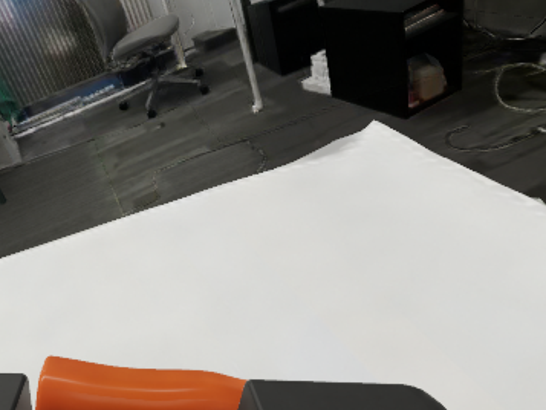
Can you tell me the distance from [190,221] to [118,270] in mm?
101

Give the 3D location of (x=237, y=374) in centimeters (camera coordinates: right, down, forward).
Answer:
(-3.6, 13.7, 38.1)

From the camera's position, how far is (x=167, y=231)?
54.1 centimetres

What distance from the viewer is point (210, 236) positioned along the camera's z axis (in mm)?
526

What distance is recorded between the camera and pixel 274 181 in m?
0.59

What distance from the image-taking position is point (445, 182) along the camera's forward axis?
522 millimetres

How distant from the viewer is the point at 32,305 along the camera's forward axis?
47.9cm

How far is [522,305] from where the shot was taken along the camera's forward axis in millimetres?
398

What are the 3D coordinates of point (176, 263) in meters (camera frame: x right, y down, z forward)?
(-0.111, 0.068, 0.499)

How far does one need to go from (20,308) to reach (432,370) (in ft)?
1.30

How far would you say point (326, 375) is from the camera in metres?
0.37

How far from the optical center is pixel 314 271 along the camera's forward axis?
462 millimetres

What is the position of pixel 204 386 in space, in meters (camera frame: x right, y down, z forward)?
(-0.021, 0.050, 0.128)

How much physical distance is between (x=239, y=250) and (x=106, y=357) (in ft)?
0.56

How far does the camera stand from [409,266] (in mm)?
451

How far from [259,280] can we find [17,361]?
248 mm
